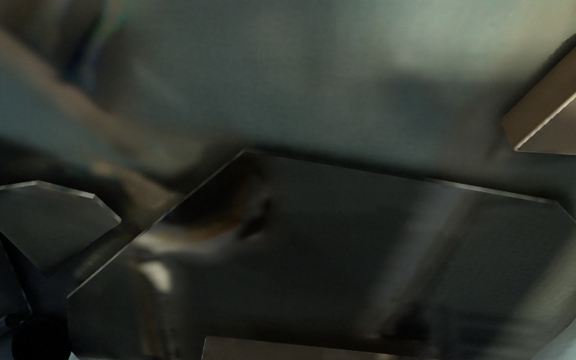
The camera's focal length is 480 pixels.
Operator: Depth estimate for the spot at column 196, row 321, please. Answer in centimeters.
Robot: About 10.2 centimetres
Operator: Estimate the true distance between the spot at column 196, row 321 and the spot at column 151, row 354. Answer in centimeters.
Robot: About 2.4 centimetres
Operator: Checking: how far is the spot at column 268, row 224 from the spot at column 195, row 150 in centimeters?
Robot: About 1.7 centimetres
Operator: Report the depth value at the spot at column 151, row 354. Answer in centimeters.
Robot: About 11.7 centimetres
